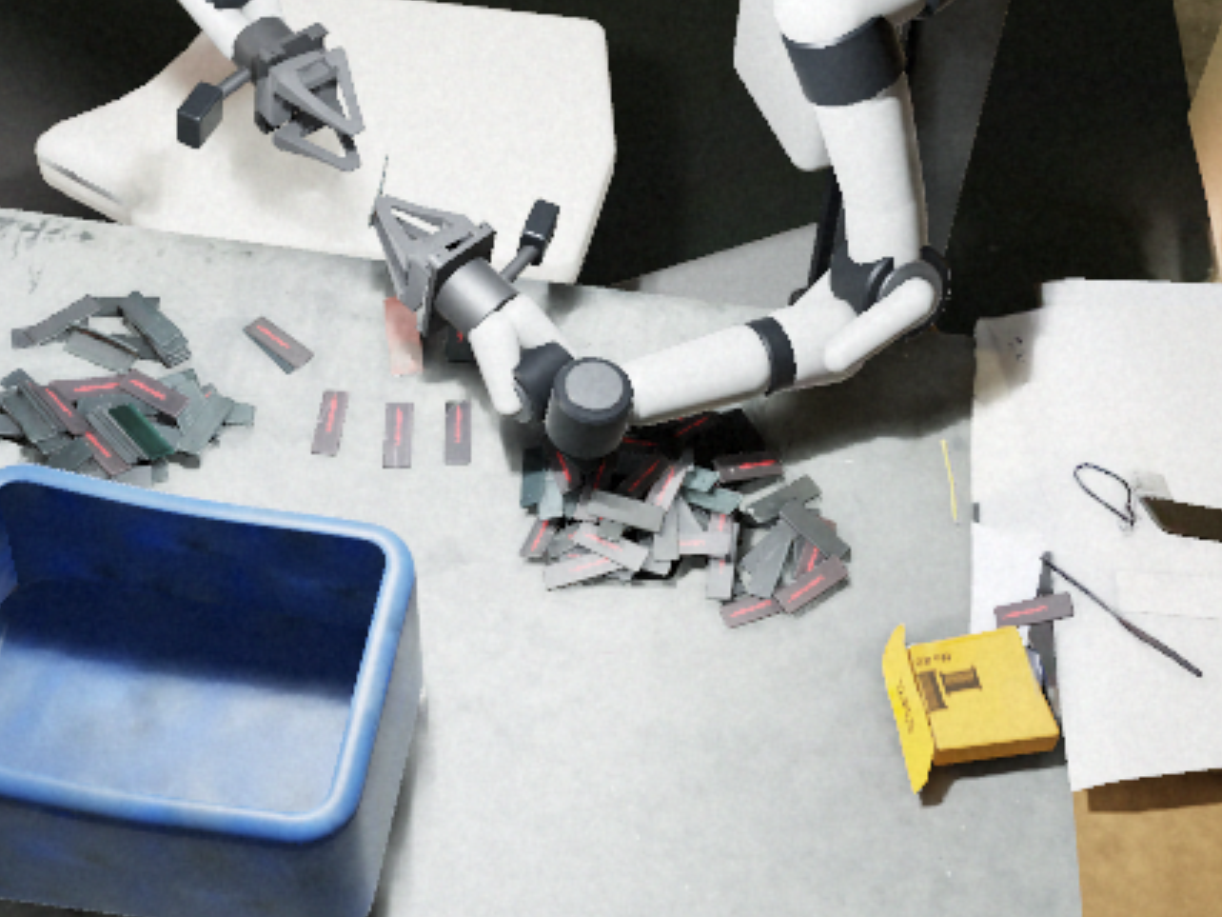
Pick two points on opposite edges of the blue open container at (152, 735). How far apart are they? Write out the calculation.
Real size ≈ 28.6 cm
Endpoints: (122, 913), (193, 497)
Apparent size = √((193 − 122)² + (913 − 497)²) = 422 px
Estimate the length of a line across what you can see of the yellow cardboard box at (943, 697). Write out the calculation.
Real size ≈ 11.8 cm
Endpoints: (894, 713), (1033, 669)
Apparent size = √((1033 − 894)² + (713 − 669)²) = 146 px
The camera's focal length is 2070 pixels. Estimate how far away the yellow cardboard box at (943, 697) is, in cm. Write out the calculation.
Distance from the camera = focal length × real size / apparent size = 2070 × 11.8 / 146 = 167.3 cm
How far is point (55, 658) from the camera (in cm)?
156.4
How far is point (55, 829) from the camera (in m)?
1.350
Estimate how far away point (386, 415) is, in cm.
176.3
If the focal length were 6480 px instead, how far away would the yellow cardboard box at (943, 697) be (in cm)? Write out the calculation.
Distance from the camera = focal length × real size / apparent size = 6480 × 11.8 / 146 = 523.7 cm
